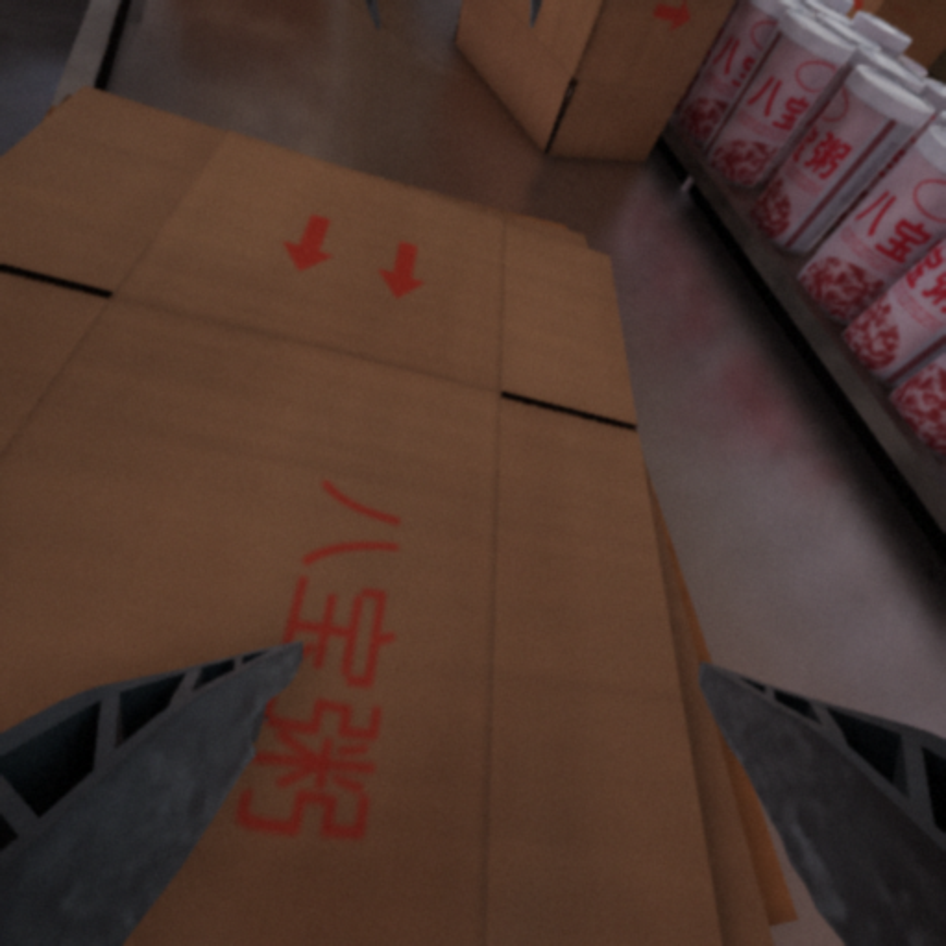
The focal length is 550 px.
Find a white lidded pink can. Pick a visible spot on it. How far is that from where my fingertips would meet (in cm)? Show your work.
Where the fingertips would meet: at (498, 661), depth ~ 11.4 cm
White lidded pink can: at (800, 193), depth ~ 44.6 cm
Forward = object depth - fingertip depth = 44.6 - 11.4 = 33.2 cm
Right of the fingertips ~ 26.3 cm
Down from the fingertips ~ -26.8 cm
Distance = sqrt(forward**2 + right**2 + down**2) = sqrt(33.2**2 + 26.3**2 + (-26.8)**2) = 50.1 cm
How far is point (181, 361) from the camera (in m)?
0.181
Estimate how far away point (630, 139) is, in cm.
51.7
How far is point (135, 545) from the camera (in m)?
0.145
